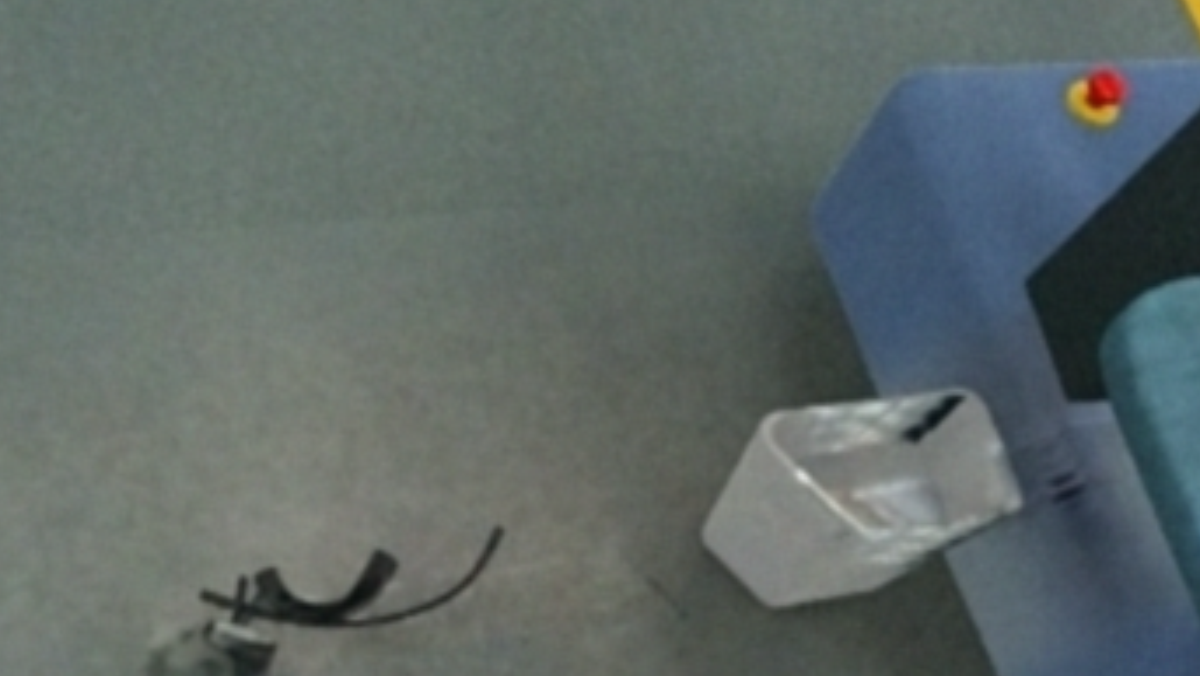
Operator: Width of the bin at pixel column 921, row 464 please.
1) 67 centimeters
2) 46 centimeters
3) 96 centimeters
4) 32 centimeters
Robot: 4)
Operator: Checking: how far is the bin at pixel column 921, row 464 from my camera right now?
1) 81 centimeters
2) 49 centimeters
3) 133 centimeters
Robot: 3)
